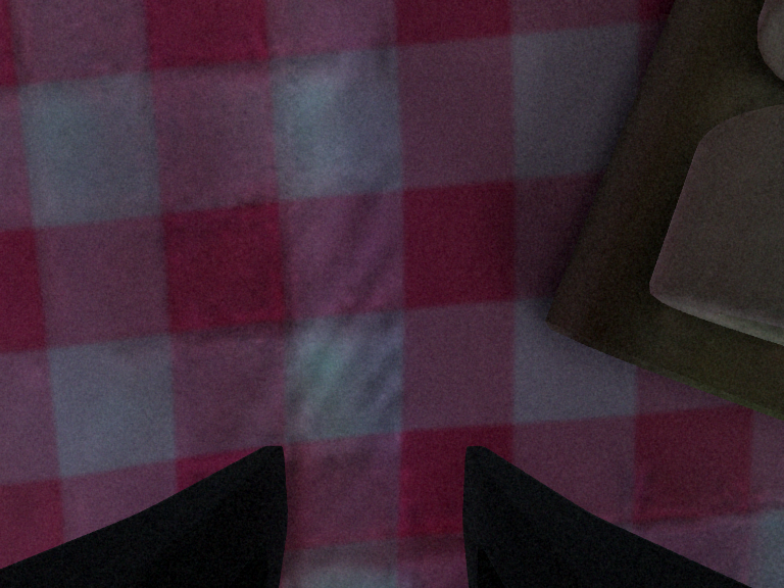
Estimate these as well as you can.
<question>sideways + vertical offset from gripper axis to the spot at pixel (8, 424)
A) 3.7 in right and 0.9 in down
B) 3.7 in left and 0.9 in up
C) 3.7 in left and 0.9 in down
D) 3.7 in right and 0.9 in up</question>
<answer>C</answer>
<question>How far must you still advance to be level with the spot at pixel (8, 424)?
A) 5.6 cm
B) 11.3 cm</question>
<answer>A</answer>
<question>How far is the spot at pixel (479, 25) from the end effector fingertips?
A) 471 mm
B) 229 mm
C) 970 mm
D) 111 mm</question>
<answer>D</answer>
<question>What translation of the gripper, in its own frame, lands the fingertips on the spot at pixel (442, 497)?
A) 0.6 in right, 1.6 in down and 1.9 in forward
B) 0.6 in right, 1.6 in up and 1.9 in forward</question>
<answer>A</answer>
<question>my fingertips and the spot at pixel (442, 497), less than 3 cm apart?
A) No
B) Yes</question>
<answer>A</answer>
